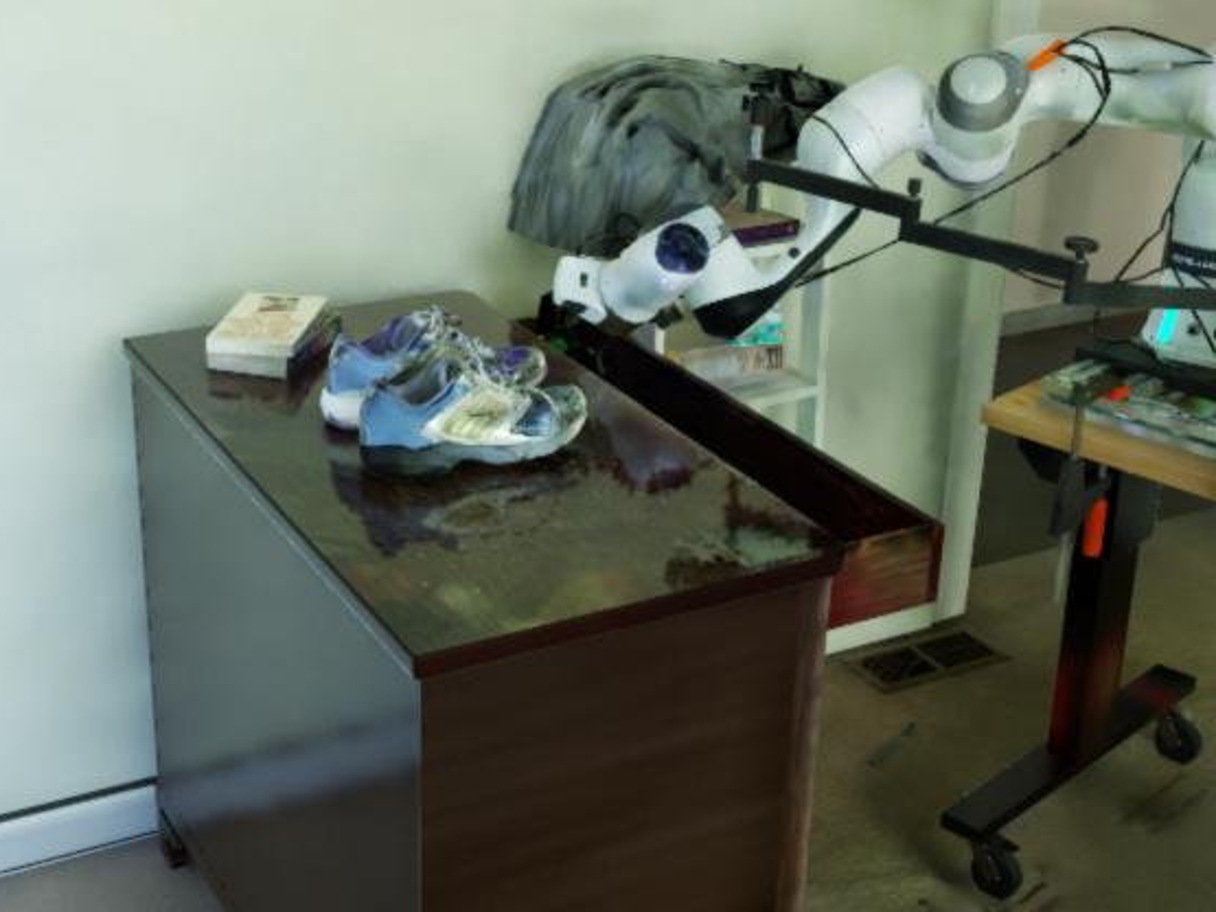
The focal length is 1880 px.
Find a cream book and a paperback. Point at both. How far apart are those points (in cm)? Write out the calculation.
Cream book: at (250, 327), depth ≈ 231.0 cm
Paperback: at (253, 365), depth ≈ 228.4 cm
Offset in the image plane ≈ 4.7 cm
Depth offset = 231.0 − 228.4 = 2.6 cm
Straight-line distance = √(offset in the image plane² + depth offset²) = √(4.7² + 2.6²) = 5.4 cm
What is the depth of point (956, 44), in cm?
297.2
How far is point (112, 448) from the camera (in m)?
2.512
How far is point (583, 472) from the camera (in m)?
2.048
